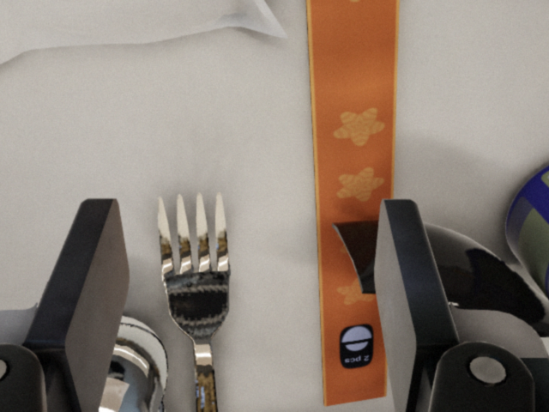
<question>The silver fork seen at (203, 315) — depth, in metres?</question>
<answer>0.239 metres</answer>
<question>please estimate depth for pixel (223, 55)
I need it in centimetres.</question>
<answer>19.5 centimetres</answer>
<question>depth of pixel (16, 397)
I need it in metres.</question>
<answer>0.078 metres</answer>
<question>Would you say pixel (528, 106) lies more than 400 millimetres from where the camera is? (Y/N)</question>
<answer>N</answer>
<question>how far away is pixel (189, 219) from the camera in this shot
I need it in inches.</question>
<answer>8.8 inches</answer>
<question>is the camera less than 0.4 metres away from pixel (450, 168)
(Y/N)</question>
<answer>Y</answer>
